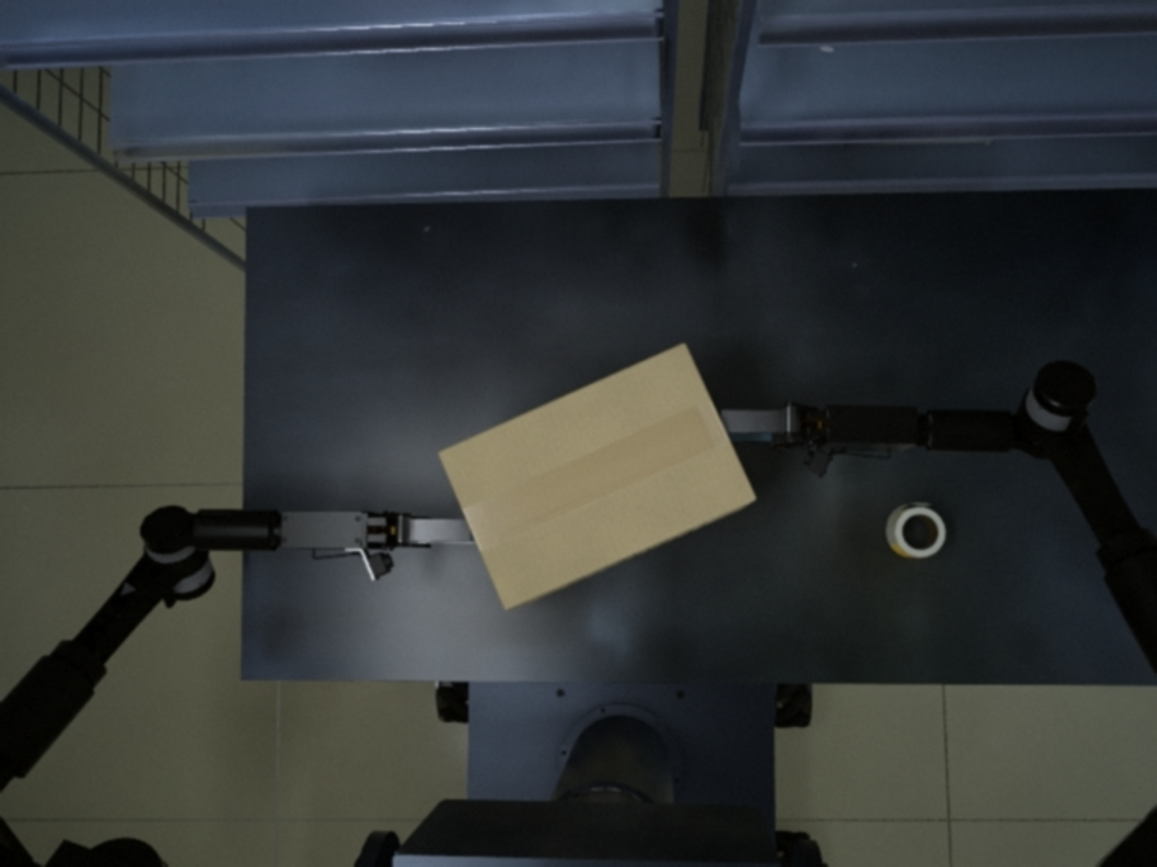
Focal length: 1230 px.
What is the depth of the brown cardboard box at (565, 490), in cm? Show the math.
Real size: about 28.4 cm
Endpoints: (471, 532), (721, 421)
Size in the image = sqrt((721 - 471)^2 + (532 - 421)^2) = 274 px
Depth = focal length * real size / size in the image = 1230 * 28.4 / 274 = 127.5 cm
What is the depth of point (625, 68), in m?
1.53
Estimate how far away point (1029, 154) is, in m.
1.74
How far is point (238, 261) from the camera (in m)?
2.10
